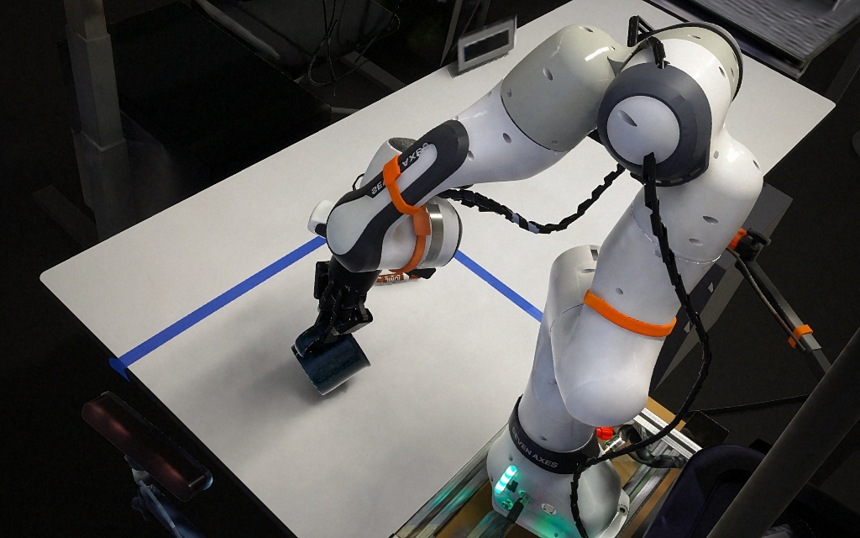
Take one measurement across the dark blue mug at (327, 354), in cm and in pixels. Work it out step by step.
True size ≈ 9.2 cm
Edges: (304, 370), (354, 337)
Apparent size = √((354 − 304)² + (370 − 337)²) = 60 px
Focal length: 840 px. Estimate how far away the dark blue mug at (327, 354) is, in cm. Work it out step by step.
Distance = focal length × true size ÷ apparent size = 840 × 9.2 ÷ 60 = 128.8 cm
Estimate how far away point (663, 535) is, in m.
1.049
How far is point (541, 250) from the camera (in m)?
1.704
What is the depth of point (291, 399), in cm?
136.7
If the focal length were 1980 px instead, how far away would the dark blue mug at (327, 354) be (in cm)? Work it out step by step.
Distance = focal length × true size ÷ apparent size = 1980 × 9.2 ÷ 60 = 303.6 cm
